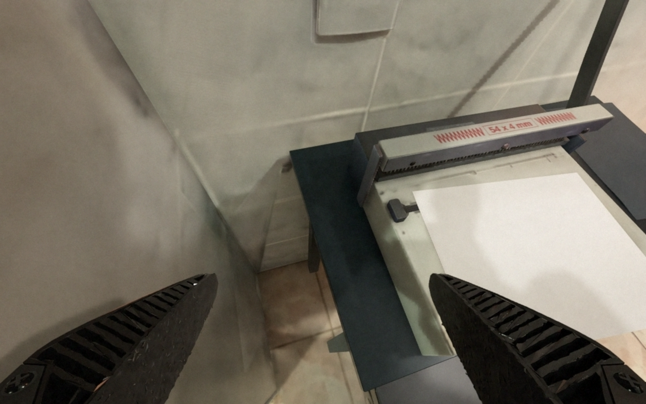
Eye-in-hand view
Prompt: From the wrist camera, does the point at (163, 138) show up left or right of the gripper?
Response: left

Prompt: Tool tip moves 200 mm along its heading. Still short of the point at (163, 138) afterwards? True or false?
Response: True

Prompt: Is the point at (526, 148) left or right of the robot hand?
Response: right

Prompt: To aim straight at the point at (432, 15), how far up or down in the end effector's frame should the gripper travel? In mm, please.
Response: 188 up

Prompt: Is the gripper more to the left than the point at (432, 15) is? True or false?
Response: True

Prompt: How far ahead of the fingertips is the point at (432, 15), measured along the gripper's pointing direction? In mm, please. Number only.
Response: 341

